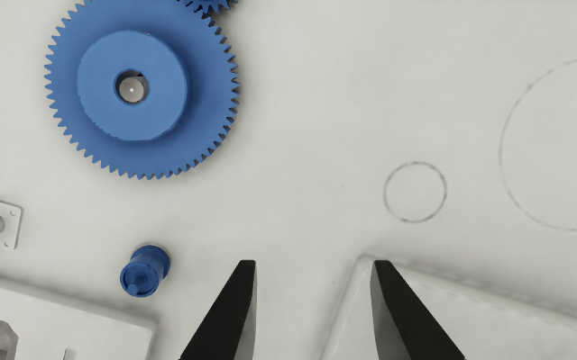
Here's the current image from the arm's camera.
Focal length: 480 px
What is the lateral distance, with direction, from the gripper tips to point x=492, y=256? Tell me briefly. 6.9 cm to the right, more or less.
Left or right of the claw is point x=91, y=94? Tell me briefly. Left, I think.
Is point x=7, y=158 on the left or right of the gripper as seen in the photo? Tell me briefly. Left, no doubt.
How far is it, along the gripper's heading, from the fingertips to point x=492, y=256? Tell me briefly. Approx. 3.7 cm.
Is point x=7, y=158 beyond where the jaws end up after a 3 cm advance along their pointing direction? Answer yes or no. yes
